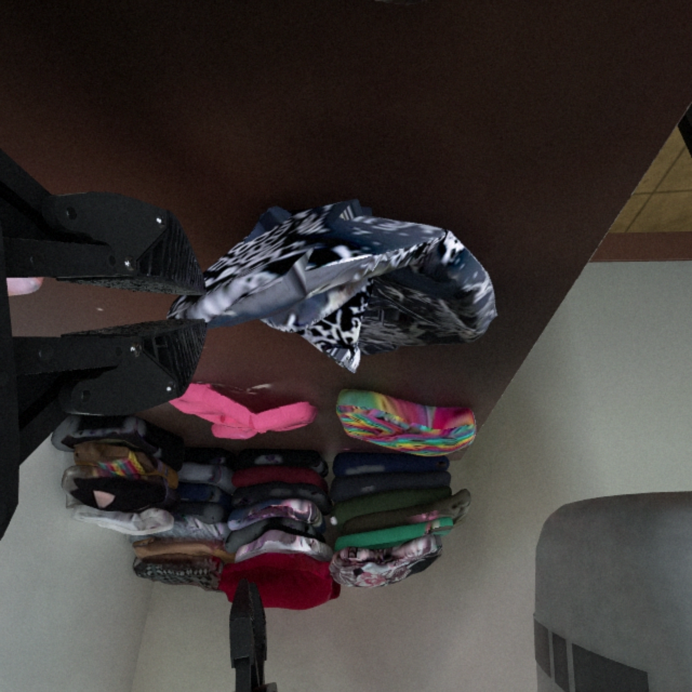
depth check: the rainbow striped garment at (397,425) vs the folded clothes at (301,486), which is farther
The folded clothes
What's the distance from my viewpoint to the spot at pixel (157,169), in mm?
~252 mm
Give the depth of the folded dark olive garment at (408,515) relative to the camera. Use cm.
~93.5 cm
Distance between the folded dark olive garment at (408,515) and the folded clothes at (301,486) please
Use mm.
~262 mm
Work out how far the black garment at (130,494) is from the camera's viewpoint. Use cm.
~80.6 cm
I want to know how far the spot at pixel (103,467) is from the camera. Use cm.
~79.3 cm
